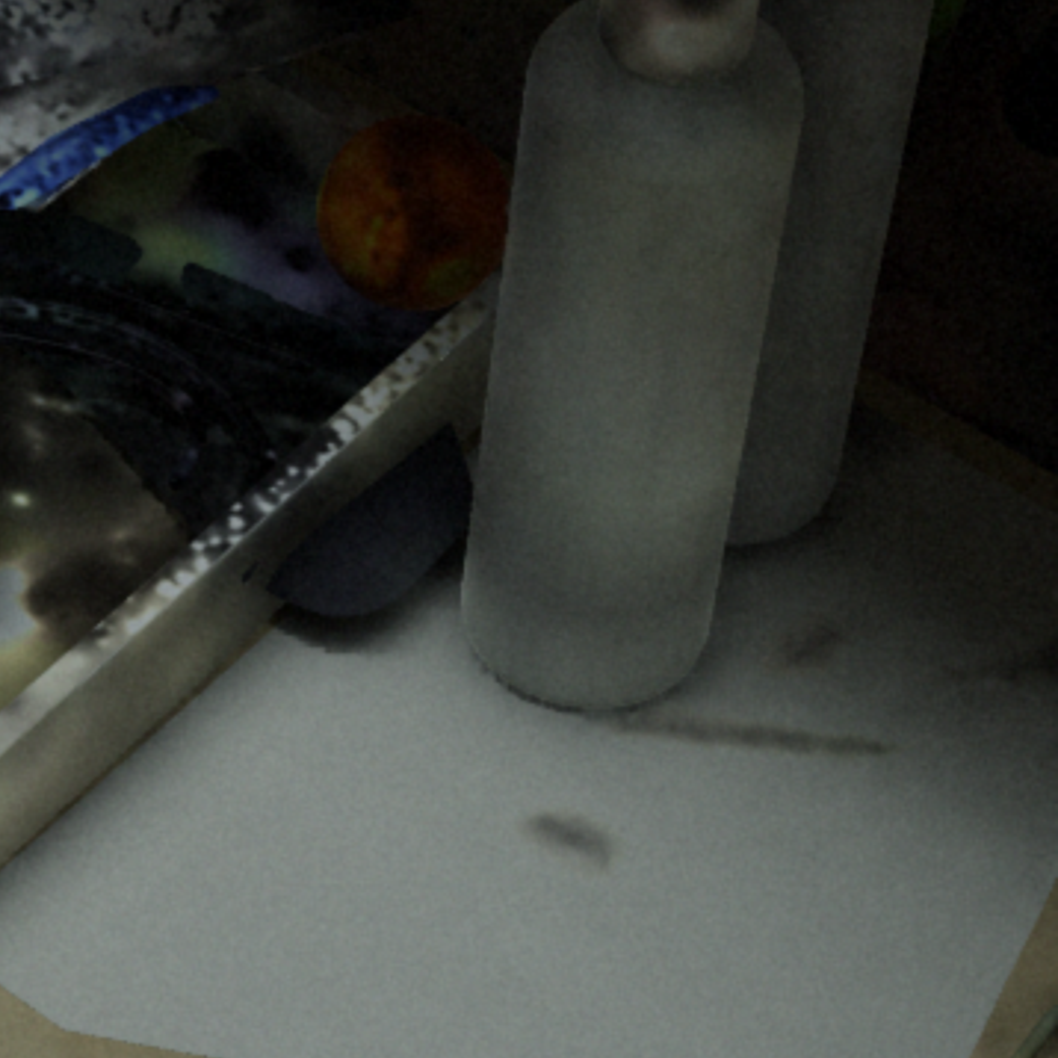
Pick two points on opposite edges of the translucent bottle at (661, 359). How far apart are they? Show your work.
Actual span ≈ 5.0 cm
Edge pixels: (493, 335), (756, 374)
Apparent span = sqrt((756 - 493)^2 + (374 - 335)^2) = 266 px
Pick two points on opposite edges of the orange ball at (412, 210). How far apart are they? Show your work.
Actual span ≈ 4.1 cm
Edge pixels: (412, 115), (412, 310)
Apparent span = 310 - 115 = 195 px
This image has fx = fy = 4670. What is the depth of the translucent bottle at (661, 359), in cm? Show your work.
Distance = focal length * actual span / apparent span = 4670 * 5.0 / 266 = 87.8 cm
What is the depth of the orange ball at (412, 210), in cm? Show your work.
Distance = focal length * actual span / apparent span = 4670 * 4.1 / 195 = 98.2 cm
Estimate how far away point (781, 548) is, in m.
0.97
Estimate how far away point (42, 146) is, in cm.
96.7
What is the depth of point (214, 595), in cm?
91.7
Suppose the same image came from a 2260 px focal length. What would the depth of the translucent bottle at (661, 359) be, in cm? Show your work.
Distance = focal length * actual span / apparent span = 2260 * 5.0 / 266 = 42.5 cm
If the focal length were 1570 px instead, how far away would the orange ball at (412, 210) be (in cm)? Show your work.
Distance = focal length * actual span / apparent span = 1570 * 4.1 / 195 = 33.0 cm
